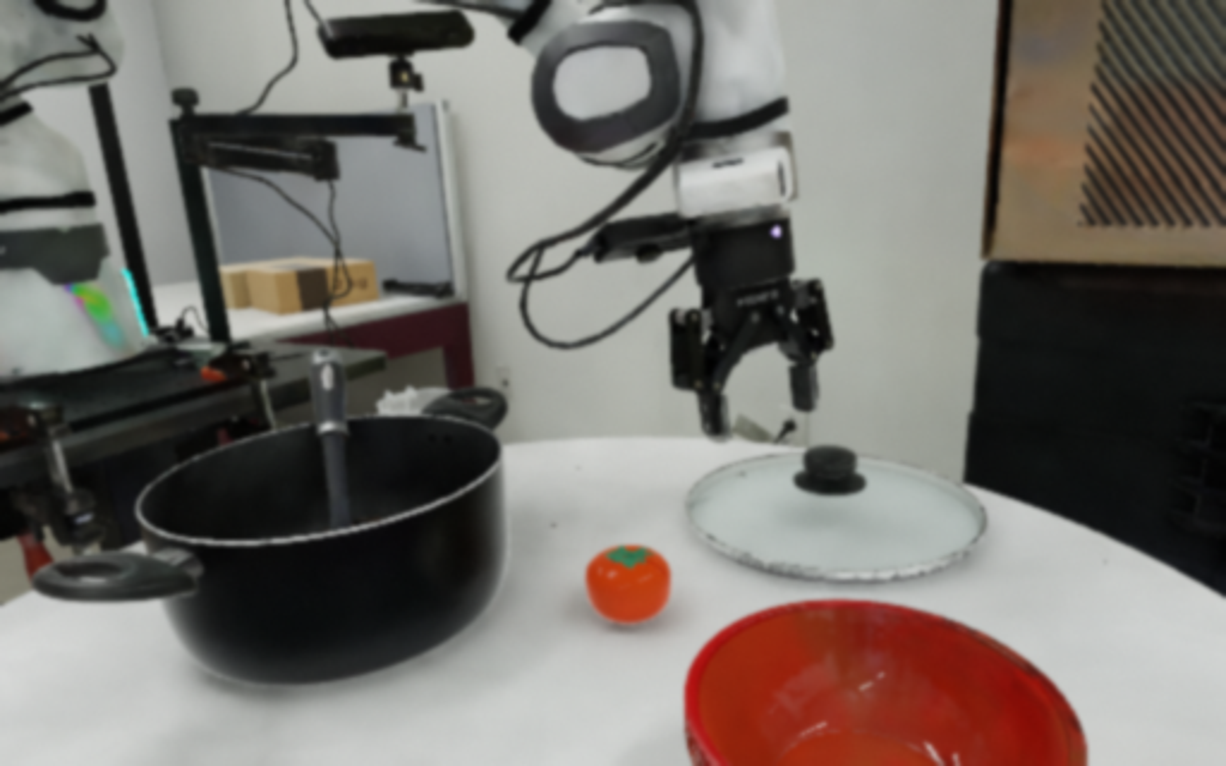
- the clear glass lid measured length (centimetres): 24.4
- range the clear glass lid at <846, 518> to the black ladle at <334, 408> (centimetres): 42.5
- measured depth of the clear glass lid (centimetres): 60.8
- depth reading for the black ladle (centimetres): 65.1
